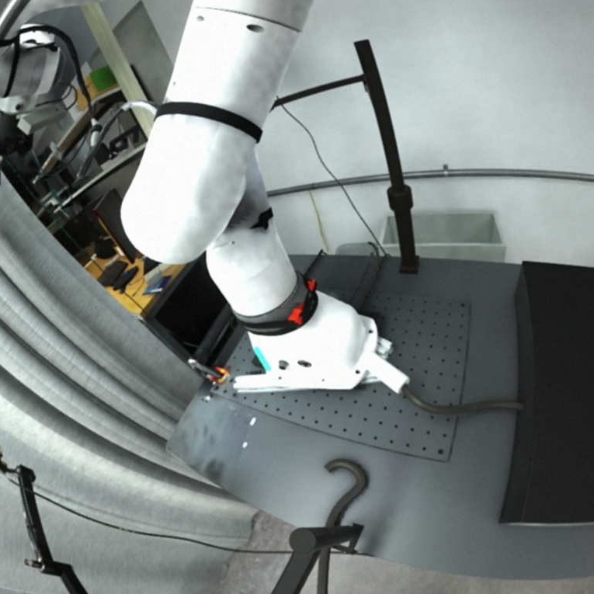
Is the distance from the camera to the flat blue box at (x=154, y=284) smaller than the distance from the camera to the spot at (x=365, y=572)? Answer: no
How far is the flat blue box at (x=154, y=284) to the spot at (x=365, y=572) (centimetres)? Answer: 190.2
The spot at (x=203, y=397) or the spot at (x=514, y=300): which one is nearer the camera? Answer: spot at (x=514, y=300)
